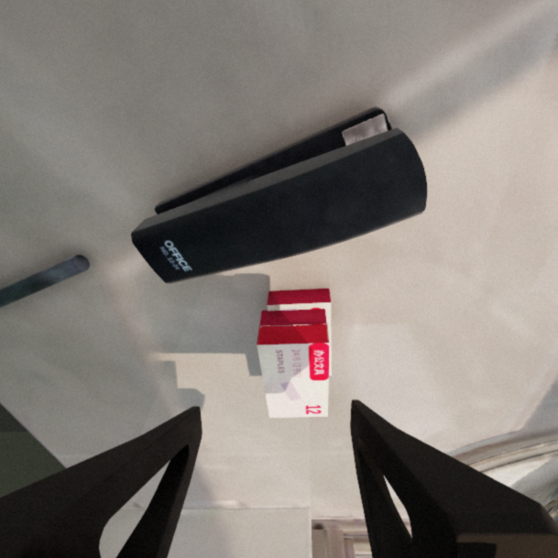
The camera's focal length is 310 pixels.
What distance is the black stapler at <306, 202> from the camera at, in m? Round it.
0.10

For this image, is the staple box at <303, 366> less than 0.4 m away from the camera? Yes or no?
Yes

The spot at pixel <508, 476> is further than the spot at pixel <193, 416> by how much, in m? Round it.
0.16

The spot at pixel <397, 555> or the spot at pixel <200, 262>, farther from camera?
spot at pixel <200, 262>

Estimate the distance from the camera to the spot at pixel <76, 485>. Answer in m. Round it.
0.07

